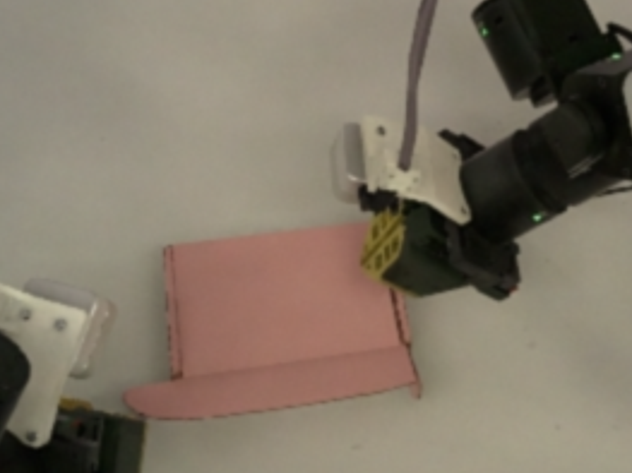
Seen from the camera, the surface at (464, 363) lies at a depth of 821mm.
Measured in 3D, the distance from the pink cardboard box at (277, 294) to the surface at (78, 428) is 217mm.
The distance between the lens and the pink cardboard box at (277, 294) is 808mm.
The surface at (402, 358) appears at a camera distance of 772mm.
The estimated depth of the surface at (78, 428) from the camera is 620mm.
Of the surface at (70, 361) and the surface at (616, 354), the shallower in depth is the surface at (70, 361).
